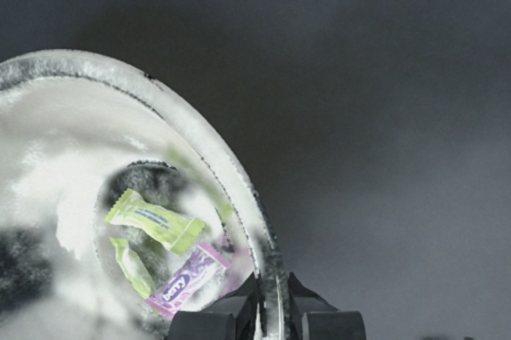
Relative to the gripper, how far over to the left or right is the green candy seen at (166, 226)? Round it.

Left: 7 cm.

how about the green candy seen at (166, 226), up or down from the gripper's centerline in the gripper cam?

Up.

if the hand moves 20 cm straight ahead, does it still fall short of the green candy seen at (166, 226)
Yes or no?

No.

